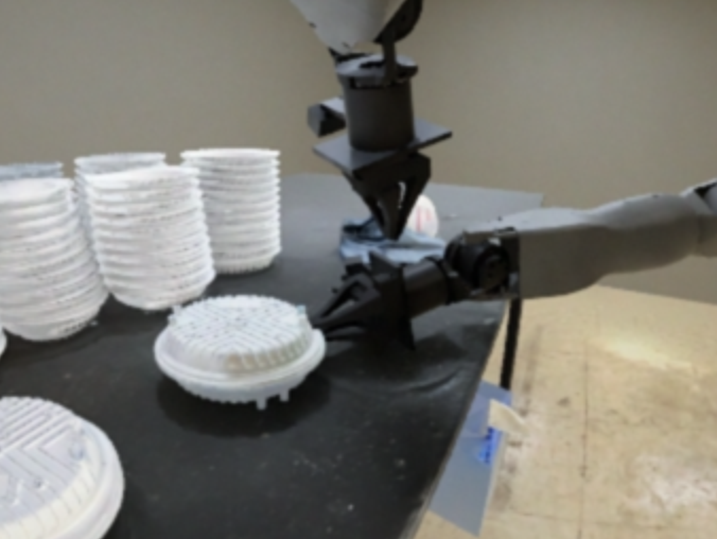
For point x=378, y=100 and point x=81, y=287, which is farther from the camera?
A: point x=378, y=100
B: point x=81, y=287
B

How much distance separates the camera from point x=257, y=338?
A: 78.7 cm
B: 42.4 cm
B

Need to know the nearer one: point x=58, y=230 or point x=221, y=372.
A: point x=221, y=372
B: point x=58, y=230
A

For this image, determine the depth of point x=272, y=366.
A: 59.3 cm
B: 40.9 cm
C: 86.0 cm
B

